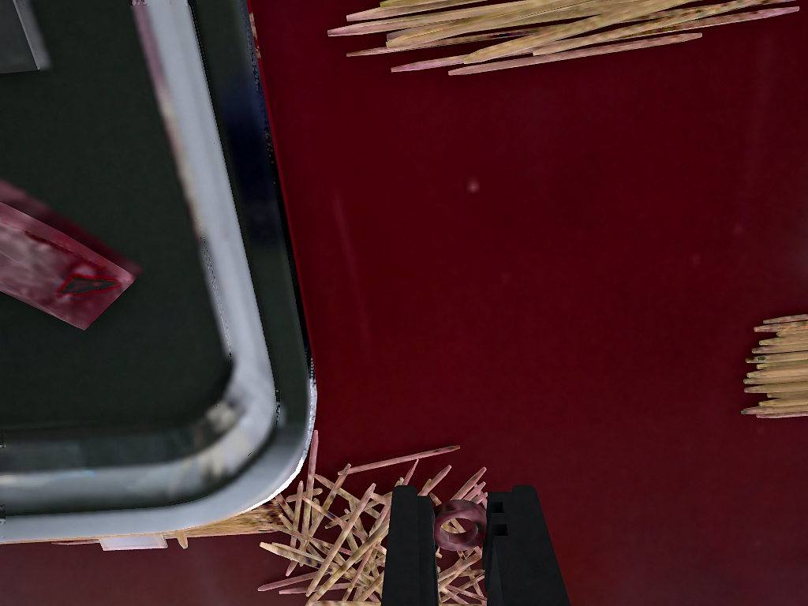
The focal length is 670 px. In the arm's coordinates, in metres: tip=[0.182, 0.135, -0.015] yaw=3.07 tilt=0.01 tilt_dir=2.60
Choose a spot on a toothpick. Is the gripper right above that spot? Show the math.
Toothpick: at (608, 18)
Where the gripper would land: (444, 343)
Offset right in the picture ≈ 0.024 m
Offset up in the picture ≈ 0.067 m
Picture right, in the arm's axes = (cos(yaw), sin(yaw)) = (cos(3.07), sin(3.07)) = (-0.997, 0.072)
Picture up, in the arm's axes = (-sin(yaw), cos(yaw)) = (-0.072, -0.997)
Move = offset right × picture right + offset up × picture up = 0.024 × (-0.997, 0.072) + 0.067 × (-0.072, -0.997) = (-0.029, -0.065) m
Target = tip + move = (0.182, 0.135) + (-0.029, -0.065) = (0.153, 0.070) m
Distance to move = √((-0.029)² + (-0.065)²) = 0.071 m
Lined up (within 0.02 m)? 0.071 ≥ 0.02, so no
